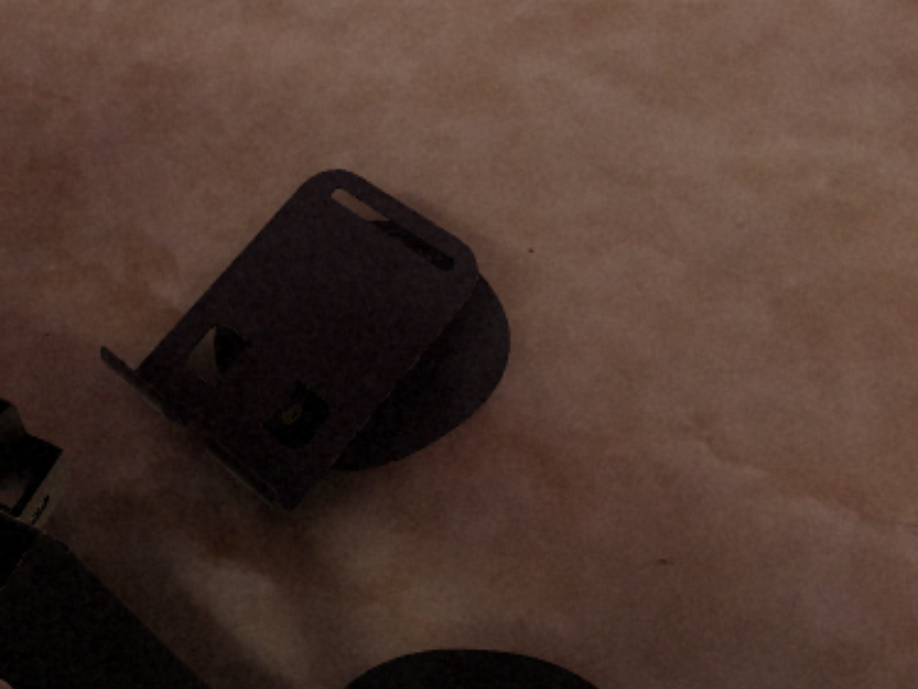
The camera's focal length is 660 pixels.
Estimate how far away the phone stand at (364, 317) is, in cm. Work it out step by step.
Actual size ≈ 8.1 cm
Opposite edges: (206, 446), (460, 240)
Size in pixels = √((460 − 206)² + (446 − 240)²) = 327 px
Depth = focal length × actual size ÷ size in pixels = 660 × 8.1 ÷ 327 = 16.3 cm
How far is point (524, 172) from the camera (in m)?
0.226
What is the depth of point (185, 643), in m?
0.161
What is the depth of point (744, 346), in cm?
19.2
